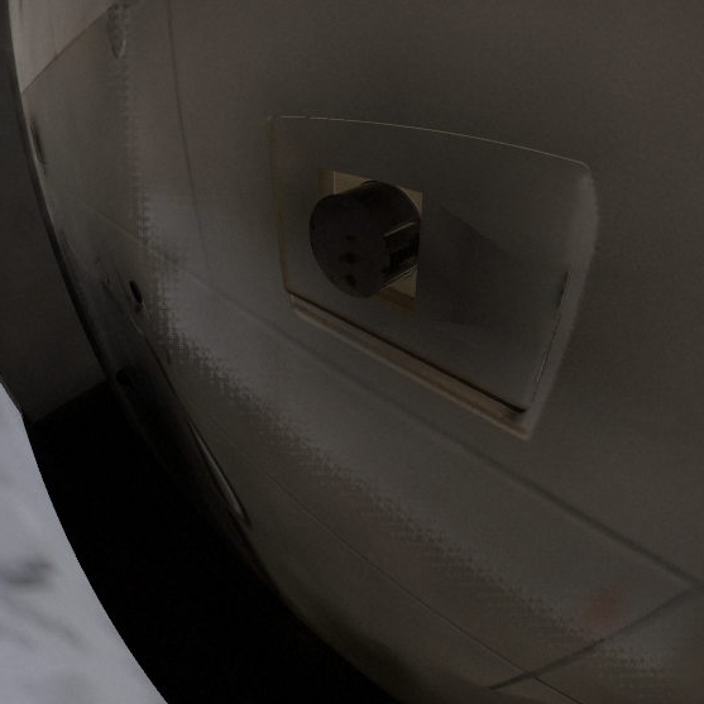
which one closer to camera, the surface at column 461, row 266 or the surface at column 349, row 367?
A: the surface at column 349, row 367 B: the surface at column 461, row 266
B
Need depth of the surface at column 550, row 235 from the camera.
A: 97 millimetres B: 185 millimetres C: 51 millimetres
A
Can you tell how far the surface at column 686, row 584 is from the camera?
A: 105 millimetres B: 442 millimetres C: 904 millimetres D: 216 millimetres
A
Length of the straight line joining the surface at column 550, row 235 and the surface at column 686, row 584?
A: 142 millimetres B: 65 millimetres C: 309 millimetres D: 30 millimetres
A
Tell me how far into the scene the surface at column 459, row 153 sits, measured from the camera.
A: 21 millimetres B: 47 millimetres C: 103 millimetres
C
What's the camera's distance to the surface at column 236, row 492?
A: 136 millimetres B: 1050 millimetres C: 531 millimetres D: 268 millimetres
C
